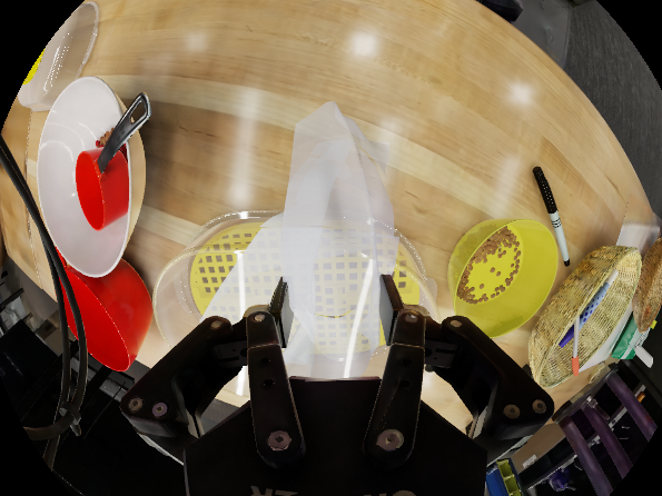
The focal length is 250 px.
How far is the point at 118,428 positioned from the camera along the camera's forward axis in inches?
24.63

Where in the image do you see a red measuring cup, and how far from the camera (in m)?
(97,207), 0.168 m

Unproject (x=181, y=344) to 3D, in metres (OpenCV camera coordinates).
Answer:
(-0.057, 0.036, 0.077)

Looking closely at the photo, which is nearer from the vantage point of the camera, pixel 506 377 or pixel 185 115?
pixel 506 377

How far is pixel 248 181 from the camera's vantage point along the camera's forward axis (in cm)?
19.8

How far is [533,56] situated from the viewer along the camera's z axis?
135 mm

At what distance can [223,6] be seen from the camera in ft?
0.443

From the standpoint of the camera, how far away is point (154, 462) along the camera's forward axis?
22.99 inches

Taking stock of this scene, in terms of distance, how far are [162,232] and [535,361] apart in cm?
45.9

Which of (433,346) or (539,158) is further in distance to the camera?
(539,158)

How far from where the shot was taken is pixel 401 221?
0.207 meters

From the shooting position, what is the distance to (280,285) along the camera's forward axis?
12.6 cm

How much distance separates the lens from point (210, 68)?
16.0 cm

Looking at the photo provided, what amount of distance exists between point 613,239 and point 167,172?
583mm

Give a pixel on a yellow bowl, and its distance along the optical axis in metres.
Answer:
(543, 246), 0.176 metres

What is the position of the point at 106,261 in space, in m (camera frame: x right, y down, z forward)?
(-0.203, 0.011, 0.160)

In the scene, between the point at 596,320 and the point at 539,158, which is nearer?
the point at 539,158

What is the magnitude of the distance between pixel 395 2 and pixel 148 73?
0.238 m

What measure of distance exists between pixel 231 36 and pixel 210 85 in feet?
0.162
